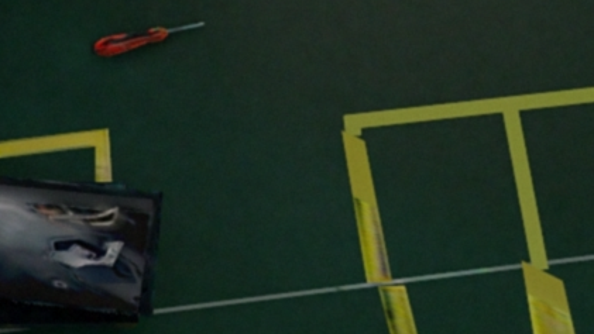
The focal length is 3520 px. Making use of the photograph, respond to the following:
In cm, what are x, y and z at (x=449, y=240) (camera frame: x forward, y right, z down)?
(443.9, 19.2, 9.2)

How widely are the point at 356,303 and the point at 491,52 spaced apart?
39.0 centimetres

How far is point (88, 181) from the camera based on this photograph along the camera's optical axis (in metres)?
4.456

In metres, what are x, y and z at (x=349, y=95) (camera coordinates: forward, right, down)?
(4.514, 0.067, -0.092)

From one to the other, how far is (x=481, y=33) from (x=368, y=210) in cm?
29.0

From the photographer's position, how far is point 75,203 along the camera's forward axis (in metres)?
4.361

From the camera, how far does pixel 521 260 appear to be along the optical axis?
4.432 metres

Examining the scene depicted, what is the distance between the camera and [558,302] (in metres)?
4.411

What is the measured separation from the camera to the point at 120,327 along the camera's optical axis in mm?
4334

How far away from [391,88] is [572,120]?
0.768ft

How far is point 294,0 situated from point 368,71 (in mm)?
138

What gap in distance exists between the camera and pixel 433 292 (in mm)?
4411

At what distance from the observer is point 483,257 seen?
443.2 cm

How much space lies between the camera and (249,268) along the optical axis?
441.6cm

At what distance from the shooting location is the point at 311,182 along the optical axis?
14.647 feet

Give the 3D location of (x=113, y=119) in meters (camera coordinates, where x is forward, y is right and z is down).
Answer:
(4.491, -0.234, -0.061)
